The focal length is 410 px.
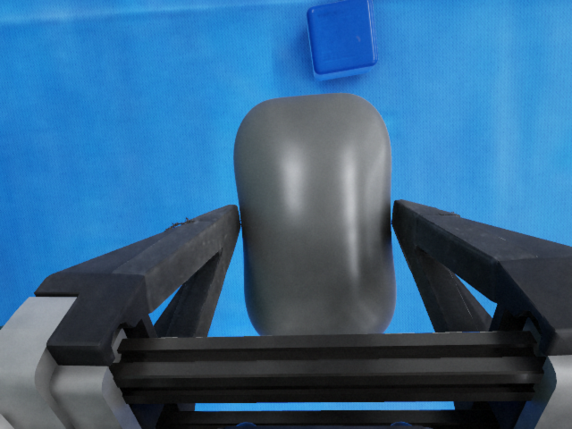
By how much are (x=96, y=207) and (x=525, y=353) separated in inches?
12.43

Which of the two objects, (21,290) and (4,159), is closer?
(4,159)

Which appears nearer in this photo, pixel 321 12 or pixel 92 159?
pixel 321 12

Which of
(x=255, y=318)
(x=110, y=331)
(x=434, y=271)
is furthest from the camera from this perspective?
(x=255, y=318)

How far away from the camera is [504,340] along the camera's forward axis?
0.083 metres

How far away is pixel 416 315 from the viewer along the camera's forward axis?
1.066 ft

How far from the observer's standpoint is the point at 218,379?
0.082 metres

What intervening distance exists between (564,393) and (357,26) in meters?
0.229

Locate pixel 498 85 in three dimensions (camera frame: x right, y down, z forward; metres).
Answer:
(0.149, -0.091, 0.288)

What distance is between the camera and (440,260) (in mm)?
120

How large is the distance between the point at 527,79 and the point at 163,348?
304 millimetres

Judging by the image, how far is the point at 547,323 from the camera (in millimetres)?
74

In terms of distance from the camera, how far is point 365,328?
16.0 centimetres

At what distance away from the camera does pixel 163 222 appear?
1.065 feet

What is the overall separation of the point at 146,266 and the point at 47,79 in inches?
11.07

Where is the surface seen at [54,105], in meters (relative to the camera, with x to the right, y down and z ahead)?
(-0.176, -0.084, 0.312)

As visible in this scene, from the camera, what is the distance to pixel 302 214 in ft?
0.486
